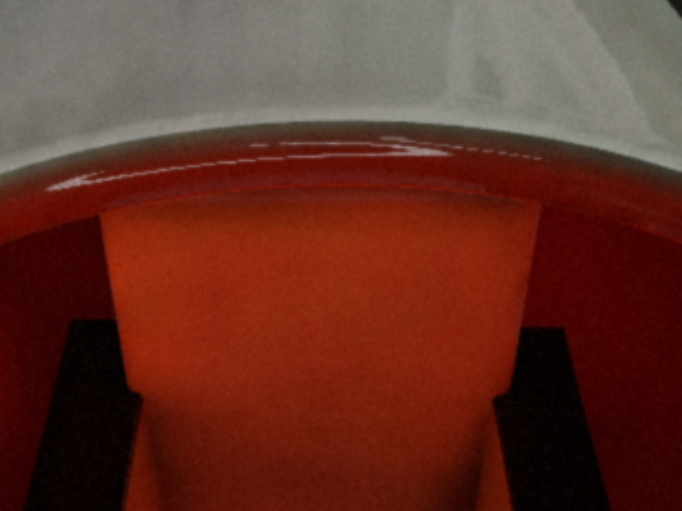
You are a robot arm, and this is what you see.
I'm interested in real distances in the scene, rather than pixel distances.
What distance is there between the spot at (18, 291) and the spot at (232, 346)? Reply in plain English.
About 5.4 centimeters, straight-line.
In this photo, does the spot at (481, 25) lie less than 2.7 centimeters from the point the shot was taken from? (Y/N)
N
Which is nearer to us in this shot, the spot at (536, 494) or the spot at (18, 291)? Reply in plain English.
It looks like the spot at (536, 494) is nearer.
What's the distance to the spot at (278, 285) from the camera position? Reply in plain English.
Roughly 7.8 centimeters from the viewpoint.
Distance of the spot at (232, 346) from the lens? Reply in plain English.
It's about 8.2 centimeters away.
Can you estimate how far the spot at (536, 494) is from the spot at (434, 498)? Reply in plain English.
Close to 1.7 centimeters.
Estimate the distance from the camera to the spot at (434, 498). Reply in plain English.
Estimated at 9.4 centimeters.
